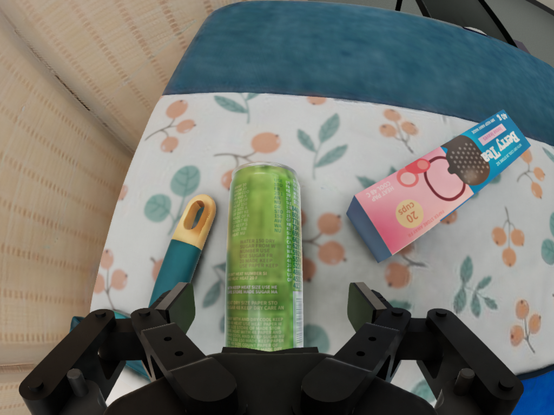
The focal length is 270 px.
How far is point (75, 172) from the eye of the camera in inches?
16.43

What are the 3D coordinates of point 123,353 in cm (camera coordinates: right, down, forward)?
(-6.2, 5.8, 8.5)

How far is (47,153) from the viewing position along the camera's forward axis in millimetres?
344

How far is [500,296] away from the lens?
0.620ft

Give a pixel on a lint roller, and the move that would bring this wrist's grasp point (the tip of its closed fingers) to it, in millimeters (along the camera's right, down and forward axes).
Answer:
(169, 273), offset (-84, 4, 59)

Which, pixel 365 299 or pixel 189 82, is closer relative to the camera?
pixel 365 299

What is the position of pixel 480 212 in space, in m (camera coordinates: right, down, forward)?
(0.204, 0.005, 0.219)

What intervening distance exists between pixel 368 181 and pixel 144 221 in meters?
0.22

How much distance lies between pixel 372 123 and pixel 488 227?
0.16 meters

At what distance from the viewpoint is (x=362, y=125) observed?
0.26 metres

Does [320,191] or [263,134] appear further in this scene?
[263,134]

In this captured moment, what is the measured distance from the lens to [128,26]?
341mm

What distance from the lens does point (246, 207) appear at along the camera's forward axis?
18.7cm

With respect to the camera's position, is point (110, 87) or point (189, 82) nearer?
point (189, 82)

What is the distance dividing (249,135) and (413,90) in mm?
204

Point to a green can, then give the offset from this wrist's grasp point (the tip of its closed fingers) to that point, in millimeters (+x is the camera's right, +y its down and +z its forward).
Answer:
[277,214], offset (4, -45, 39)

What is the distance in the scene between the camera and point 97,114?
468 millimetres

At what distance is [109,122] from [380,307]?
24.45 inches

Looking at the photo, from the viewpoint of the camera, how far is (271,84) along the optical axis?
29.6 cm
